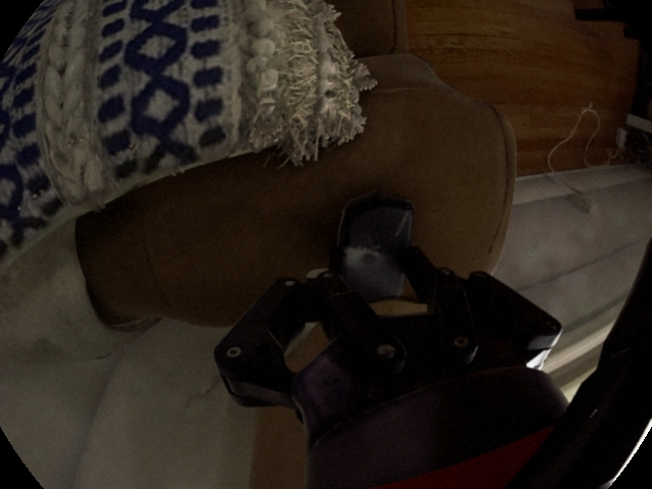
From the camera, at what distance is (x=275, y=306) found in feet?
0.330

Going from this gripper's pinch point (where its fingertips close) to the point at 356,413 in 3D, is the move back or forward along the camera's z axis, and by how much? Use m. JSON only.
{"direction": "back", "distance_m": 0.114}

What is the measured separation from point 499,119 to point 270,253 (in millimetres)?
229

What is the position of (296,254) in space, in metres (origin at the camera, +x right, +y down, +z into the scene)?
(-0.023, 0.008, 0.205)

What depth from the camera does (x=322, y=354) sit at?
0.079m

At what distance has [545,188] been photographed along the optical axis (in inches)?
29.94

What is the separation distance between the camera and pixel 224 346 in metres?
0.078

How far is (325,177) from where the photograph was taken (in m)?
0.183

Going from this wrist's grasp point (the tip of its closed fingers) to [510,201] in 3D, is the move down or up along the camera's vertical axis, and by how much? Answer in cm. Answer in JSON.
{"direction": "up", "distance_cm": 4.8}

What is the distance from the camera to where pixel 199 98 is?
0.407ft

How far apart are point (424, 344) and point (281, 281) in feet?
0.227

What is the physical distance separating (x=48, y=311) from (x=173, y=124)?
0.348m

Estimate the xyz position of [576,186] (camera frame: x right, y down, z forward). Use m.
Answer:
(1.074, -0.247, 0.712)

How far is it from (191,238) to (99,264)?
0.580 ft

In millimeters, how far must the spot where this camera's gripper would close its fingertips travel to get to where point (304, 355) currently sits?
126

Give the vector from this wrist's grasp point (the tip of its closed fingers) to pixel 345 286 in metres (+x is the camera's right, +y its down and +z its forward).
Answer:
(-0.023, 0.010, -0.058)

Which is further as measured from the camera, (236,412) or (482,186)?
(236,412)

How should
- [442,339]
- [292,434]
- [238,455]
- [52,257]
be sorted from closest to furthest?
[442,339] < [292,434] < [52,257] < [238,455]

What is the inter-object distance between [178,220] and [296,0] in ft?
0.683

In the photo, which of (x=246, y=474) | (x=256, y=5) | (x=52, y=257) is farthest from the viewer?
(x=246, y=474)

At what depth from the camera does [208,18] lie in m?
0.108

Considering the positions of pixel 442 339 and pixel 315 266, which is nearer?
pixel 442 339

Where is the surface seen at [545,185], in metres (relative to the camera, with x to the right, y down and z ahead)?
(0.914, -0.244, 0.777)

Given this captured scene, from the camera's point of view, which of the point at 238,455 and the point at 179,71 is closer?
the point at 179,71

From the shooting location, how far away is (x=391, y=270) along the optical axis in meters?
0.168

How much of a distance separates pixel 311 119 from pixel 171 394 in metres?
0.683

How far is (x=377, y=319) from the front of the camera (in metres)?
0.085
